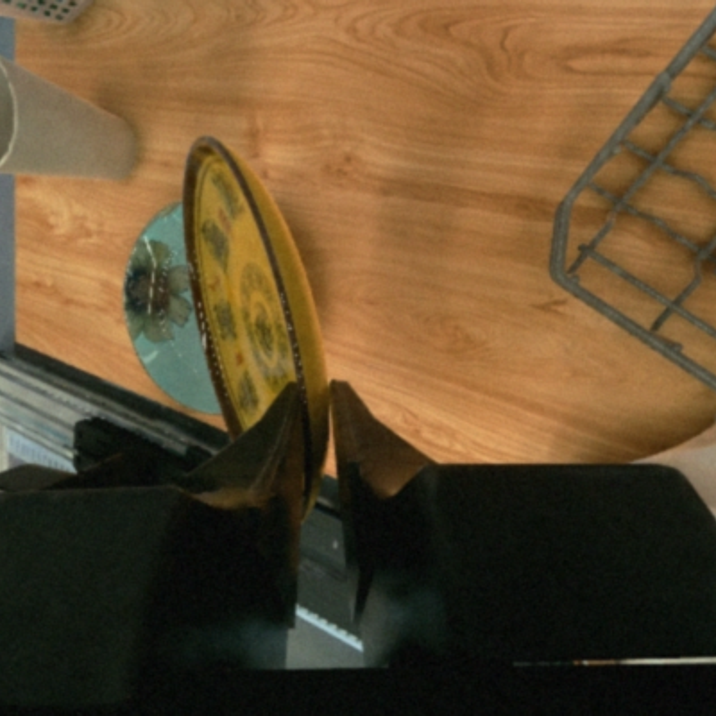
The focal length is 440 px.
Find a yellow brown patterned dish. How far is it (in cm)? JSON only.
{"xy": [251, 335], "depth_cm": 20.4}
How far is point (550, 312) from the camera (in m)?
0.321
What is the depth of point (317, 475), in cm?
12.8
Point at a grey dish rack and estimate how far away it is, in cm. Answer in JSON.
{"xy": [690, 51], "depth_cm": 19.4}
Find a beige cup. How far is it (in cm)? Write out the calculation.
Position in the image: (8, 126)
Opposite edges: (12, 173), (58, 86)
Span in pixels = √((58 − 12)² + (173 − 86)²) = 98 px
True span ≈ 8.2 cm
Distance from the camera = focal length × true span / span in pixels = 440 × 8.2 / 98 = 36.8 cm
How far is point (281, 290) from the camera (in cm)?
11.0
